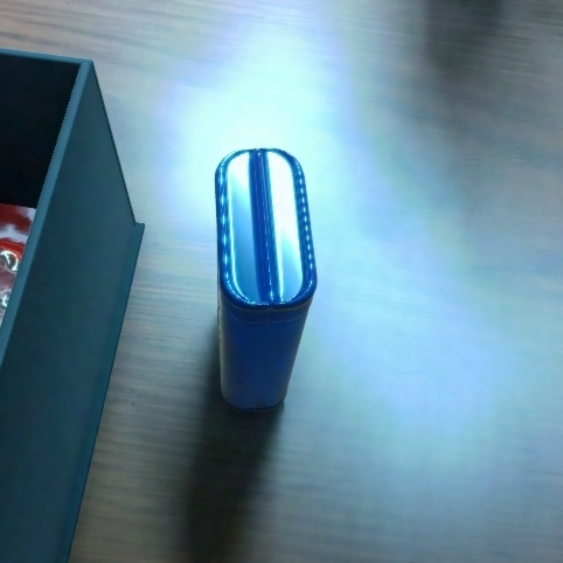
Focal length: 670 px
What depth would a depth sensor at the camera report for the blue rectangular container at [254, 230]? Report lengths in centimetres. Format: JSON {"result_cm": 15.1}
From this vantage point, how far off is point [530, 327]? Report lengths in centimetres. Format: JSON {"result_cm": 23.4}
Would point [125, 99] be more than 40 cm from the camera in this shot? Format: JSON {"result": false}
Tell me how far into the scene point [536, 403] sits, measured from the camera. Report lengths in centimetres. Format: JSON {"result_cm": 22.1}
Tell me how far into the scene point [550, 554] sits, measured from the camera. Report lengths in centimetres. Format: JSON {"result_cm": 20.0}
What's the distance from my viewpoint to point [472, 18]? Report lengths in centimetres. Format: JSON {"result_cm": 30.3}
